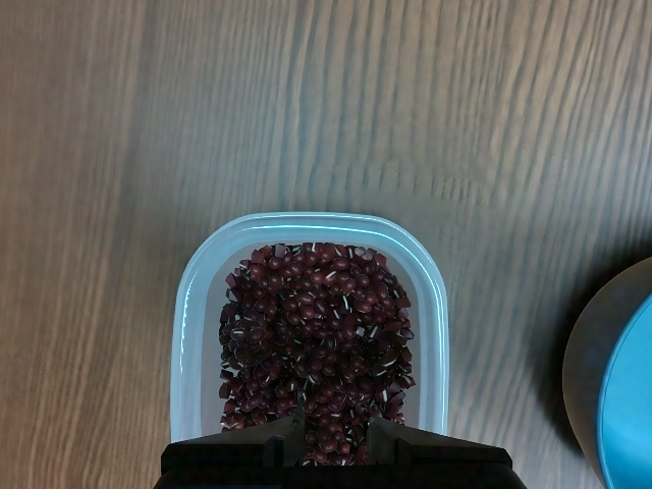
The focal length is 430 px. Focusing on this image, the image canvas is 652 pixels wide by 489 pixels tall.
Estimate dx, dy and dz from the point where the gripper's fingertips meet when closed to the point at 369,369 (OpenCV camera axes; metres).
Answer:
(0.018, -0.011, 0.047)

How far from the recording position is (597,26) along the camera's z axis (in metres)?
0.24

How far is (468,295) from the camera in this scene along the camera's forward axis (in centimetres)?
25.1

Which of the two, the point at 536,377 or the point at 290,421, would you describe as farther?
the point at 536,377

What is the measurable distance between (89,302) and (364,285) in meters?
0.17

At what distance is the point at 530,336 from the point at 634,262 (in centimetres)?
7.4

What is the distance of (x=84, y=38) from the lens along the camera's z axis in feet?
0.80

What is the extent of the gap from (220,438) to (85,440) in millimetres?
217

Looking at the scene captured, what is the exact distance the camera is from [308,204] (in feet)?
0.81

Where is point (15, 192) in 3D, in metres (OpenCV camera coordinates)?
(-0.181, -0.031, 0.249)

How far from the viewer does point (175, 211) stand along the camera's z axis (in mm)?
249

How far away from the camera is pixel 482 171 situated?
246 mm

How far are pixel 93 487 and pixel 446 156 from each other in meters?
0.29

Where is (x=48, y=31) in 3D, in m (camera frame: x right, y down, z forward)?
(-0.158, -0.122, 0.243)

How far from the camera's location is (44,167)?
0.814 feet

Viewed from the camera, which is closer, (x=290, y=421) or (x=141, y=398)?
(x=290, y=421)

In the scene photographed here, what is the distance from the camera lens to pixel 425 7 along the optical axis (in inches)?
9.46

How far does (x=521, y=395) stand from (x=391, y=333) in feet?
0.37

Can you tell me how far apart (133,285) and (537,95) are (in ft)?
0.85

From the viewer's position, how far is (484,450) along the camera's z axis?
89 mm

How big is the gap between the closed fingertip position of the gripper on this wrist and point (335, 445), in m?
0.06

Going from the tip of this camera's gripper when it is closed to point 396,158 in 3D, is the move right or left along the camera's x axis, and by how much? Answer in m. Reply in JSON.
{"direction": "right", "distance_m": 0.038}

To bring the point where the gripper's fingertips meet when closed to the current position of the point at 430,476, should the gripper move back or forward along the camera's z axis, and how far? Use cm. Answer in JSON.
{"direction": "back", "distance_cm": 8.1}

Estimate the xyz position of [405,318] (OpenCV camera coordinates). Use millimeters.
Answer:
(38, 35, 201)
